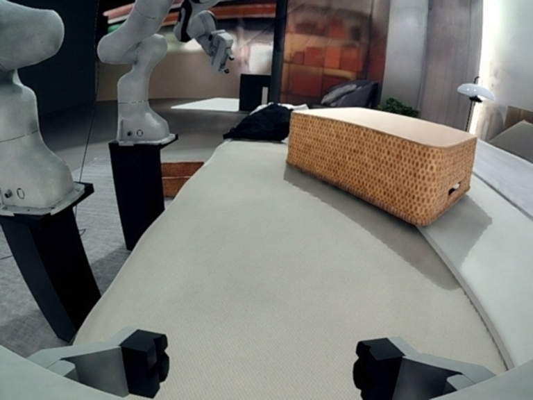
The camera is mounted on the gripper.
how far is the brown woven box seen at <404, 148> away from the gripper tips
I need it in inches. Answer in a sentence.
The brown woven box seen at <404, 148> is located 15.9 inches from the end effector's fingertips.
How far is the spot at <509, 297> displaced sideways from the gripper fingers, in inches? Answer in a sentence.
Seen from the wrist camera, the spot at <509, 297> is offset from the fingertips by 12.5 inches right.
How far must the jaws travel forward to reach the level of the spot at <335, 382>, in inches? Answer in a sentence.
The along-axis distance from the fingertips to the spot at <335, 382> works out to 4.8 inches.
